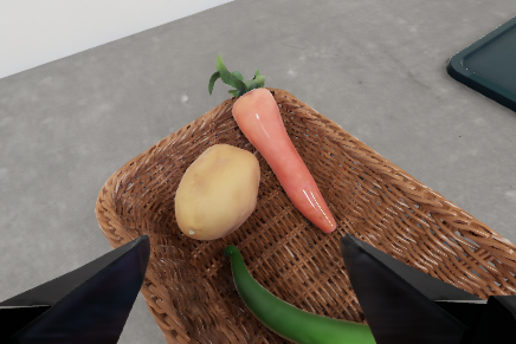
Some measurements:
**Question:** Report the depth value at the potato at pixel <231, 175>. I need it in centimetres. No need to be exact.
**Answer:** around 22 centimetres

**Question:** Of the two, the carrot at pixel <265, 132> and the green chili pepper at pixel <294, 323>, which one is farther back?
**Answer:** the carrot

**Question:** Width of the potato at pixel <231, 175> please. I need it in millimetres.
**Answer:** around 62 millimetres

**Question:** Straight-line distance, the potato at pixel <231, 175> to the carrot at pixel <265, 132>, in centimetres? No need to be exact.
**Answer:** around 5 centimetres

